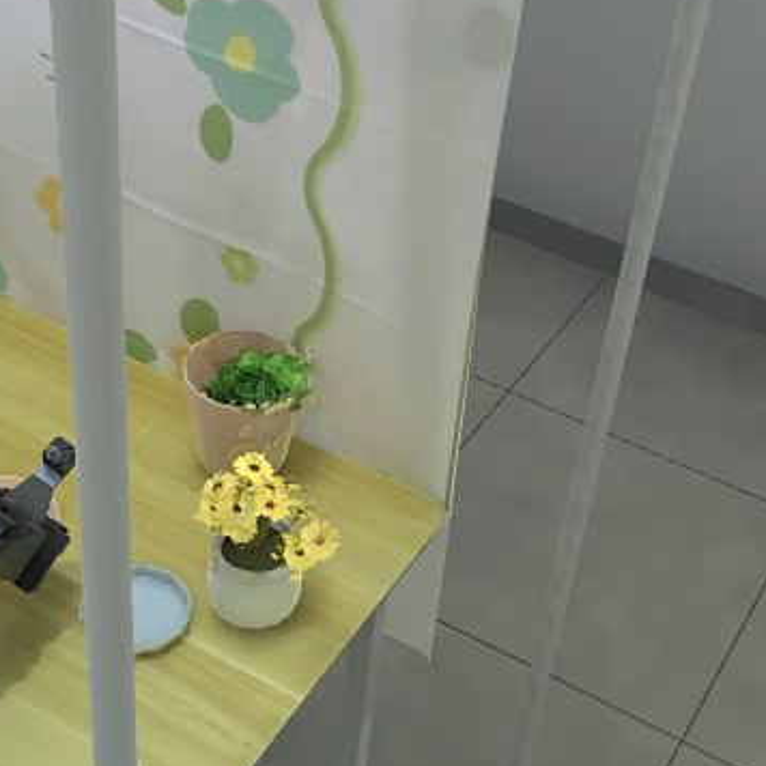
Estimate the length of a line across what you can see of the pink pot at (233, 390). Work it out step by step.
Physical size ≈ 13.7 cm
Edges: (189, 411), (316, 393)
Size in pixels = √((316 − 189)² + (411 − 393)²) = 128 px
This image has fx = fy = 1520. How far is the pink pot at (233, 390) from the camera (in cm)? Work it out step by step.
Distance = focal length × physical size ÷ size in pixels = 1520 × 13.7 ÷ 128 = 162.7 cm
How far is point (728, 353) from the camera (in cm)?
312.4
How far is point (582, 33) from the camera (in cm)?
305.1
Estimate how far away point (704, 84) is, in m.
2.970
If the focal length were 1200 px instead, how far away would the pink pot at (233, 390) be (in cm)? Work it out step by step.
Distance = focal length × physical size ÷ size in pixels = 1200 × 13.7 ÷ 128 = 128.4 cm
